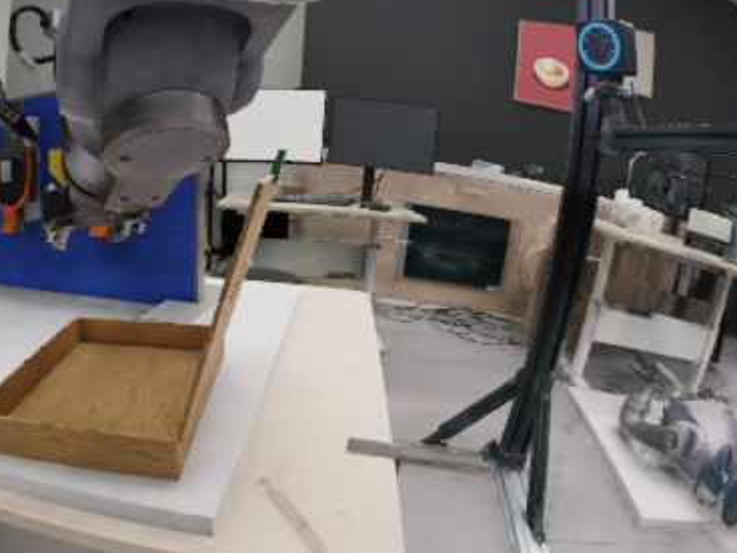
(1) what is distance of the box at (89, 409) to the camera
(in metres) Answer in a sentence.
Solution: I'd estimate 0.311 metres.
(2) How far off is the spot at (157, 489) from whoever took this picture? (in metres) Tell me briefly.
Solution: Maybe 0.253 metres.
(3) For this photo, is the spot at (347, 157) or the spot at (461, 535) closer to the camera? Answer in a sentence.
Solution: The spot at (461, 535) is closer to the camera.
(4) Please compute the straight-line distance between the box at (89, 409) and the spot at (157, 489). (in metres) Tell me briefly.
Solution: About 0.108 metres apart.
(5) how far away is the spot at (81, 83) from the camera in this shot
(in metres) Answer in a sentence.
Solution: I'd estimate 0.160 metres.
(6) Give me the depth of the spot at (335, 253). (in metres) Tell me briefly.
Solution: Roughly 2.186 metres.
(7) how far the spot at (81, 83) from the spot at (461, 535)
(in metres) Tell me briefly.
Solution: Roughly 1.209 metres in a straight line.
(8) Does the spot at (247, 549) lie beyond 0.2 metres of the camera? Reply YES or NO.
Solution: YES
